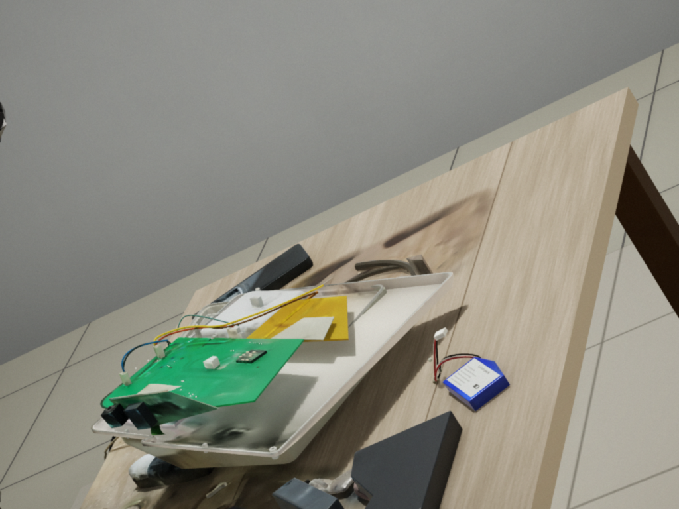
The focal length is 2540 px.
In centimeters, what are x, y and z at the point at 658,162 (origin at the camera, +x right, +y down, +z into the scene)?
(47.8, -13.9, 381.6)

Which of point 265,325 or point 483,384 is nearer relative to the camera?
point 483,384

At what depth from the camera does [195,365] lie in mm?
2249

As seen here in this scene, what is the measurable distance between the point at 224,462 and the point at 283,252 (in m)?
0.47

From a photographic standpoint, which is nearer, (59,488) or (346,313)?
(346,313)

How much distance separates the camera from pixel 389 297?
2.33 meters

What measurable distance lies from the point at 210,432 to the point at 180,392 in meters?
0.04

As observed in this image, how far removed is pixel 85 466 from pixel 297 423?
194.6cm

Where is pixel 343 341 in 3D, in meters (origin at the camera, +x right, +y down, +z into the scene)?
(0.004, 0.078, 2.280)

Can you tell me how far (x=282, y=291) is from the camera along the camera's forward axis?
93.28 inches

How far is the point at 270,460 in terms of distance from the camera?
2.24 m

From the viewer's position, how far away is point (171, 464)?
234.4 cm

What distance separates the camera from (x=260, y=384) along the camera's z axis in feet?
7.12

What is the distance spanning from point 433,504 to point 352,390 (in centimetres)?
31.5

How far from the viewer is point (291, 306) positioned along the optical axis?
7.653 ft

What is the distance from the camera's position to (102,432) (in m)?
2.23

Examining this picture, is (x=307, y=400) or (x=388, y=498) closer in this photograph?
(x=388, y=498)
